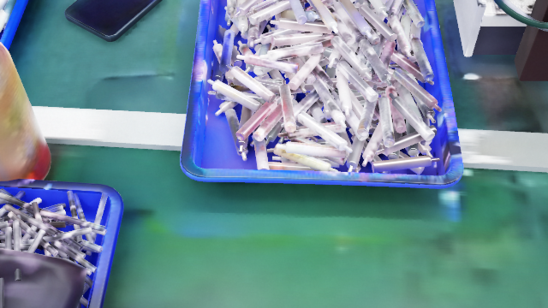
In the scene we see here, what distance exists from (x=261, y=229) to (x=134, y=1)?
1.127ft

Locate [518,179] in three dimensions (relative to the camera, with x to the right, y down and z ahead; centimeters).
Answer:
(23.9, 2.5, 73.2)

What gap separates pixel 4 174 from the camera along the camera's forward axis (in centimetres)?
69.0

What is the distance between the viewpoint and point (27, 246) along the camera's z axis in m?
0.63

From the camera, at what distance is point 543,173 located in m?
0.74

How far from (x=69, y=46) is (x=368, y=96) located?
1.163 ft

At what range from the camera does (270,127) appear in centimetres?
71.9

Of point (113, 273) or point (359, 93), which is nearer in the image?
point (113, 273)

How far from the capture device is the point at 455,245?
0.69 meters

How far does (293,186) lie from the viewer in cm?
72.8

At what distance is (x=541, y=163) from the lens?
73.3cm

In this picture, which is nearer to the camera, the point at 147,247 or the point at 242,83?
the point at 147,247

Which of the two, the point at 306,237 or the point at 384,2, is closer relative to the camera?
the point at 306,237

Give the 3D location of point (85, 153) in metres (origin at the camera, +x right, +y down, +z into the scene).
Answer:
(-0.190, 0.000, 0.753)

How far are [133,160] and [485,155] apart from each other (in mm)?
350

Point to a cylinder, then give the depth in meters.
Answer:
(423, 129), 0.700 meters

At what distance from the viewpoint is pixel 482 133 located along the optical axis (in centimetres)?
75.5

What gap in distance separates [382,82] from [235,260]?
0.24m
